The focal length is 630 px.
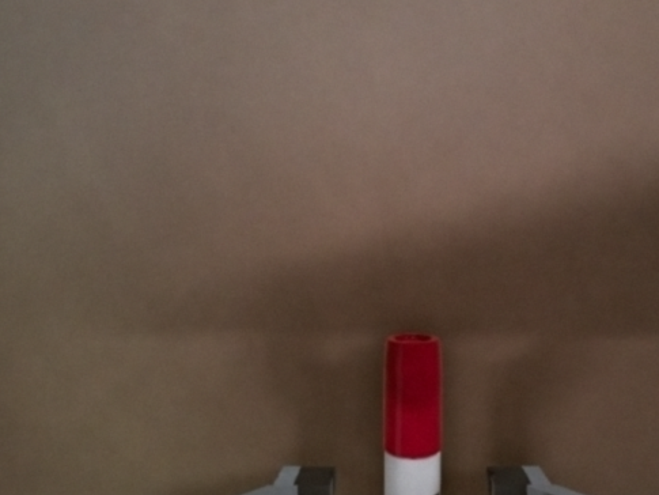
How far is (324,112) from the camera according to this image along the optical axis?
0.19m

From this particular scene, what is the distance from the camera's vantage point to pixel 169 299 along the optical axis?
0.647 ft

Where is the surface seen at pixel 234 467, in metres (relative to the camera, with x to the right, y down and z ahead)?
(-0.027, 0.064, 0.197)

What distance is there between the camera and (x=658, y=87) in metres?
0.18

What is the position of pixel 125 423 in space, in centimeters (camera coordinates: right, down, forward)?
(-6.0, 5.1, 20.0)

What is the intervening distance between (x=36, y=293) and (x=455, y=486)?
13.8cm

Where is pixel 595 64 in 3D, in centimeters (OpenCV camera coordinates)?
(8.0, -5.5, 17.9)

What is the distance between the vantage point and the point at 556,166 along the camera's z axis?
0.18 meters

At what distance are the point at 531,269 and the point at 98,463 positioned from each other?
0.462 feet

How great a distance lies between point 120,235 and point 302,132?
0.206 feet

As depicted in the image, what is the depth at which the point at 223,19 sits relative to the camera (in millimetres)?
192

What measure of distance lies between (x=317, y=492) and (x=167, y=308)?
70 mm

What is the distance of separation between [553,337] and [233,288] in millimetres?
97

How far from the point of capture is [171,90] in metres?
0.20

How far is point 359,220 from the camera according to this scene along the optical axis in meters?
0.19

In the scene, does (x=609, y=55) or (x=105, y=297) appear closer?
(x=609, y=55)

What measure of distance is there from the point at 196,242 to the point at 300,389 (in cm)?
5.4

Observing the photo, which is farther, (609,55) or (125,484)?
(125,484)

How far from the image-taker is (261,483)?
196mm

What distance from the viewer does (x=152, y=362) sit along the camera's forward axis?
0.651 ft
